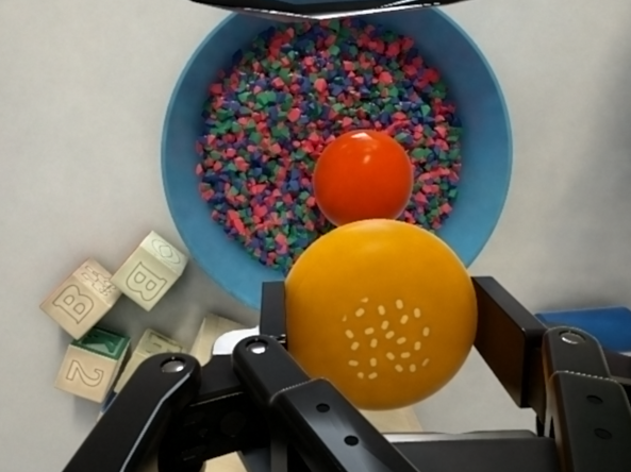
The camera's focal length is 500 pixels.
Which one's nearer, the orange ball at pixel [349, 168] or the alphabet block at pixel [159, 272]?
It's the orange ball.
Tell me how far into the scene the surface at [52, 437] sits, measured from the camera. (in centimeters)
Around 34.7 cm.
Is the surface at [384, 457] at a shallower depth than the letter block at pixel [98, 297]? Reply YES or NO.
YES
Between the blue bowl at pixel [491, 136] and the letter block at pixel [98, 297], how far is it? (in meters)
My estimate is 0.236 m.
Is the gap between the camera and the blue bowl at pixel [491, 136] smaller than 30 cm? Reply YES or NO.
YES
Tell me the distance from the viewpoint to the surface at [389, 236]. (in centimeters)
About 15.1 cm from the camera.
